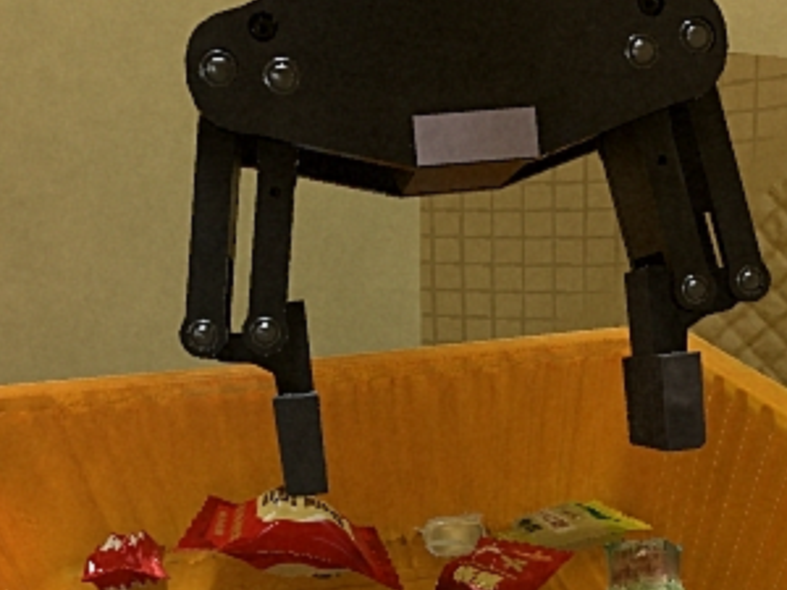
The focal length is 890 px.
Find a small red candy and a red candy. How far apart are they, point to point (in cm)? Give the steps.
Small red candy: pixel (111, 565), depth ≈ 29.7 cm
Red candy: pixel (497, 570), depth ≈ 26.5 cm
Difference in the image plane ≈ 12.5 cm
Depth difference = 29.7 − 26.5 = 3.2 cm
Distance = √(difference in the image plane² + depth difference²) = √(12.5² + 3.2²) = 12.9 cm
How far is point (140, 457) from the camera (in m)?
0.326
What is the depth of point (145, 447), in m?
0.326
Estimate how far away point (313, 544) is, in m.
0.281
